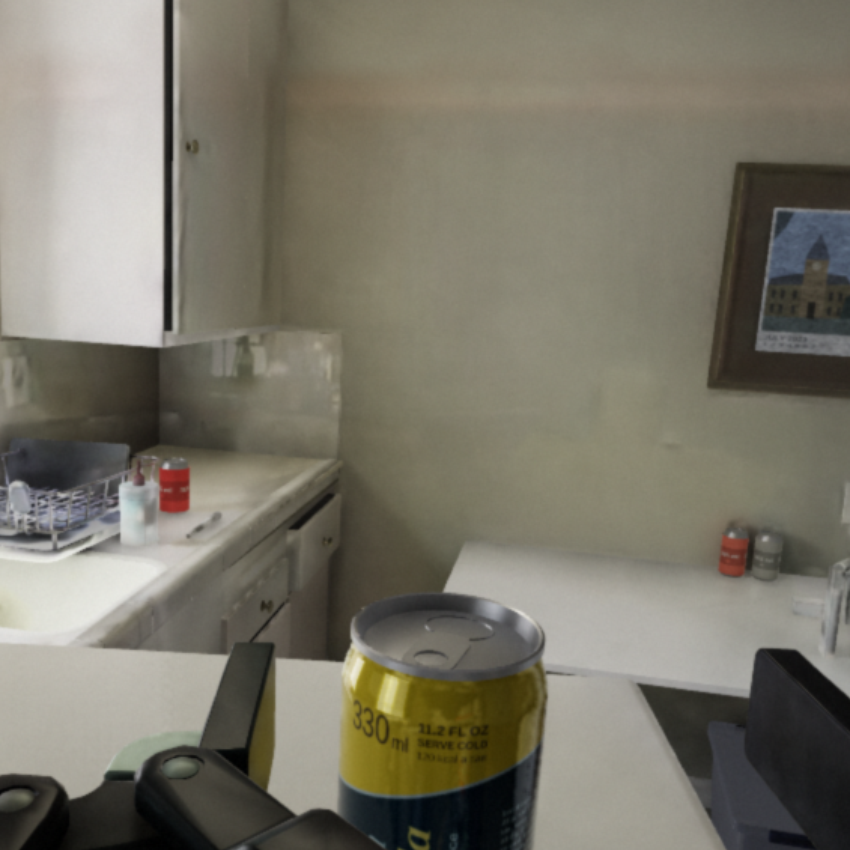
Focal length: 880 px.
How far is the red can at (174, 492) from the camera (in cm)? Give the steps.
Physical size ≈ 12.8 cm
Endpoints: (174, 457), (174, 515)
Size in pixels = 515 − 457 = 58 px
Depth = focal length × physical size ÷ size in pixels = 880 × 12.8 ÷ 58 = 194.2 cm
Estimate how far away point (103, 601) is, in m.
1.652
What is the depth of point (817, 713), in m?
0.135
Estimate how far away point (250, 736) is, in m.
0.121
